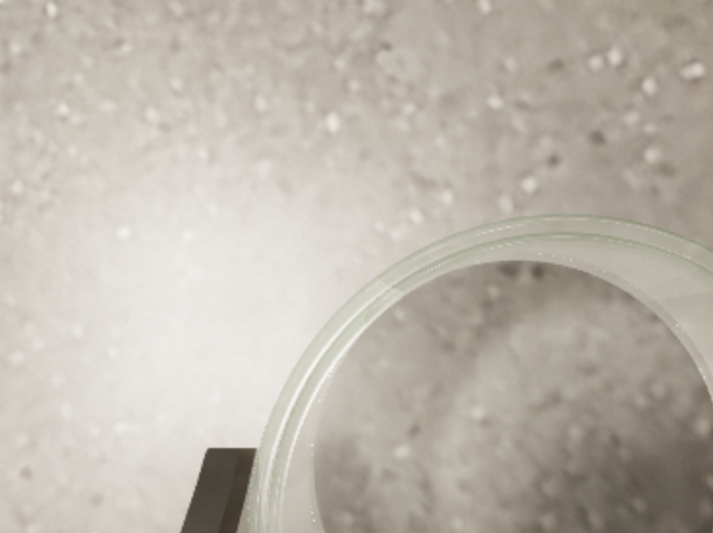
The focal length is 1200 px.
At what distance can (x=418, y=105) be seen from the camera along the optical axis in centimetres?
23.3

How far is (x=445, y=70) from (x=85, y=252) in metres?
0.078

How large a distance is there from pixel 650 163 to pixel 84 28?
0.114m

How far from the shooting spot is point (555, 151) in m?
0.231

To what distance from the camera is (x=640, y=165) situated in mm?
230

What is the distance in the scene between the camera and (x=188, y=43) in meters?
0.237

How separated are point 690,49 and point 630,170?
0.027 meters

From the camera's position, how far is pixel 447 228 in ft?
0.759

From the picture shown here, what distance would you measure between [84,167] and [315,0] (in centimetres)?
5.6

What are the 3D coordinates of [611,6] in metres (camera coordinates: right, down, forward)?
(0.050, -0.051, 0.232)

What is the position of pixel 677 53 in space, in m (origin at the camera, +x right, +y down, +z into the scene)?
(0.062, -0.042, 0.231)

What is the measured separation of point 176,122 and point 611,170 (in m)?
0.085

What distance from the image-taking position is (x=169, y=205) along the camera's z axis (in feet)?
0.772

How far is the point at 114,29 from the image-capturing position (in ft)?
0.783

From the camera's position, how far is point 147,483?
232 millimetres

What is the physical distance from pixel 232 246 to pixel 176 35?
0.141 feet

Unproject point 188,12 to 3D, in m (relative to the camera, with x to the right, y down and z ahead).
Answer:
(-0.033, -0.050, 0.238)

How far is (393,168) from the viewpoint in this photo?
233 millimetres
